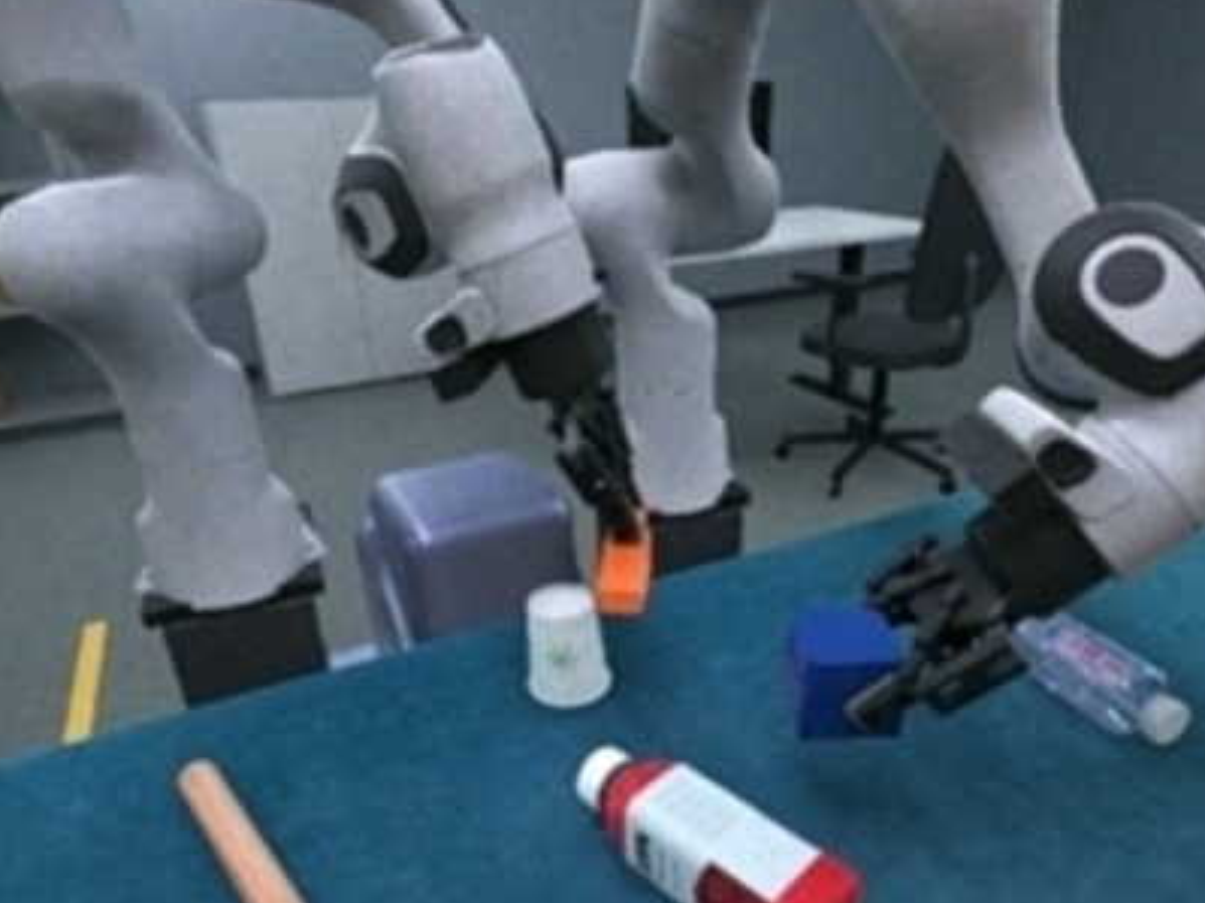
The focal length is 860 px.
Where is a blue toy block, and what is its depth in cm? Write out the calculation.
Position in the image: (862, 659)
Opposite edges: (842, 610), (842, 739)
Size in pixels = 739 - 610 = 129 px
Actual size ≈ 8.2 cm
Distance = focal length · actual size / size in pixels = 860 · 8.2 / 129 = 54.7 cm
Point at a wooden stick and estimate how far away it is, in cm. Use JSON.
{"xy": [255, 883], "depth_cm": 53.0}
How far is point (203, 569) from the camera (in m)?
0.838
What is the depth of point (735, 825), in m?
0.518
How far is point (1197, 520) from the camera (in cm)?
46.3
